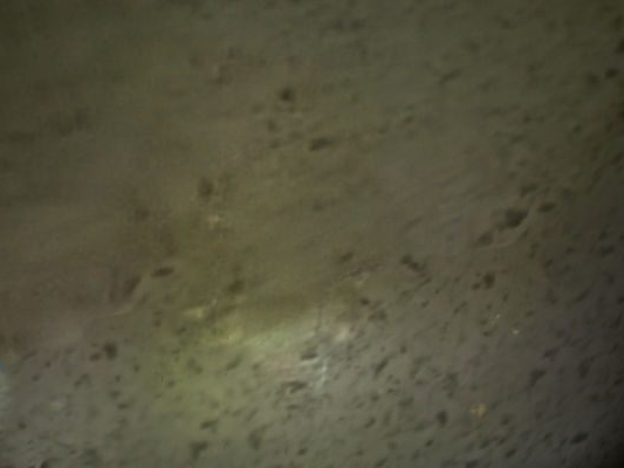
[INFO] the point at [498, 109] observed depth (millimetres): 648
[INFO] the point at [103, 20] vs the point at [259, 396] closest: point at [103, 20]
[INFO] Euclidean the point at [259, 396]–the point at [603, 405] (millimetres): 259
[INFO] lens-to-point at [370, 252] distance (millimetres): 676
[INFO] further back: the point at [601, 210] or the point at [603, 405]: point at [603, 405]
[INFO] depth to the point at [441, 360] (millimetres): 750
